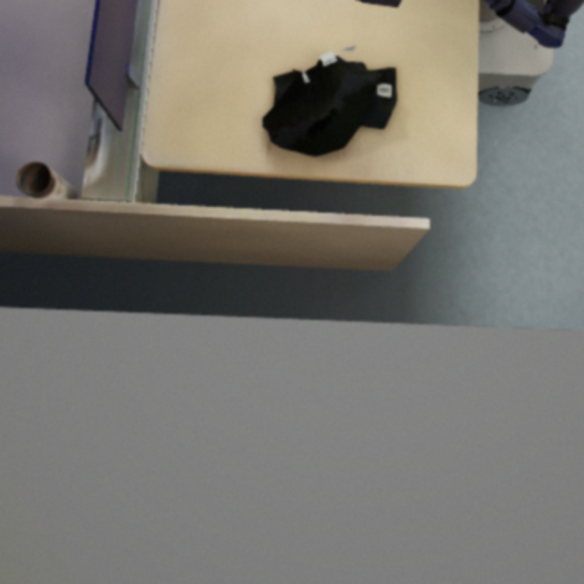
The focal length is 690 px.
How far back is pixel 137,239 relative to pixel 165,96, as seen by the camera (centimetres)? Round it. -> 28 cm.
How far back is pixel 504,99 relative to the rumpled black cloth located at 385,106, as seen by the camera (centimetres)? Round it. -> 66 cm.
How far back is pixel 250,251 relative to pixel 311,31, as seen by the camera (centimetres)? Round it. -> 39 cm.
